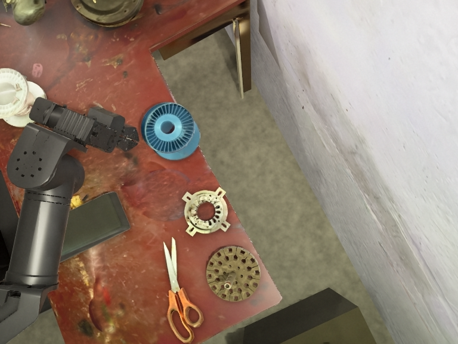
Query: Could a parallel gripper set to 0.06 m close around the brown slotted disc at (231, 280)?
Result: No
Query: Can I get the width of the blue plastic spool at (184, 129)? Give it in m.
Result: 0.160
Query: Find the depth of the brown slotted disc at (231, 280). Give it in m.
Result: 0.888
